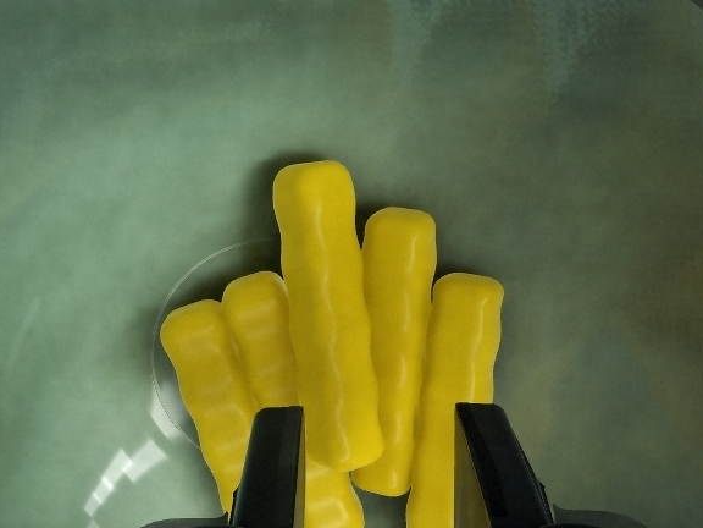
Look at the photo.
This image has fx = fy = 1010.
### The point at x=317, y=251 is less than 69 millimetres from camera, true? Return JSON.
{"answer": false}

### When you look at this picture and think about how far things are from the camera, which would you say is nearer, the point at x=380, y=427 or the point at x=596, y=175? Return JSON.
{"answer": "point at x=596, y=175"}

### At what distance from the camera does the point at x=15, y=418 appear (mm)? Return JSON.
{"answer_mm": 180}

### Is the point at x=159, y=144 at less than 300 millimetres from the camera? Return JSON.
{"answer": true}

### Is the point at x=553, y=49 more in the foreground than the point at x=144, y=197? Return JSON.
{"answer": true}

